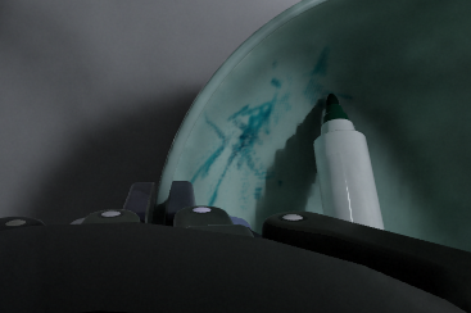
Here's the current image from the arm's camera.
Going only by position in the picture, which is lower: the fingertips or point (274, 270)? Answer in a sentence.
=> Point (274, 270) is lower in the picture.
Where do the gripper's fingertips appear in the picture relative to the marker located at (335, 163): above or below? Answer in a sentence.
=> In the picture, the gripper's fingertips are below the marker located at (335, 163).
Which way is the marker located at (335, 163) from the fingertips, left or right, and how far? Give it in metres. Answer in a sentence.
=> The side-to-side move that centers the gripper on the marker located at (335, 163) is 0.058 metres right.
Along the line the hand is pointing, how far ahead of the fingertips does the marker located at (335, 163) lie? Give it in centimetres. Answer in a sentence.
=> The marker located at (335, 163) lies ahead of the gripper tips, along the gripper axis, by 2.4 centimetres.
